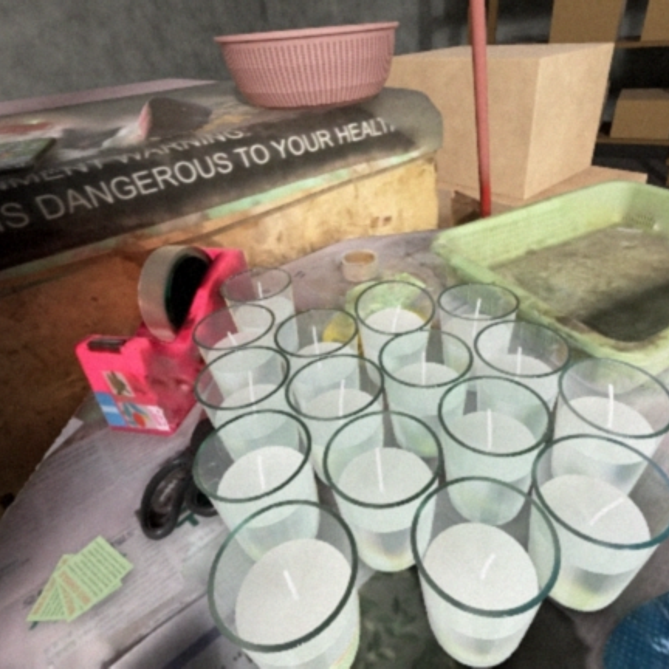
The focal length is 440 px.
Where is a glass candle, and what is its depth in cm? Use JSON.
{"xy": [302, 603], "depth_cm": 22.3}
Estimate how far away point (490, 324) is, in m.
0.35
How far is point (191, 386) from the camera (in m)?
0.42
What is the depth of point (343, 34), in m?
0.57
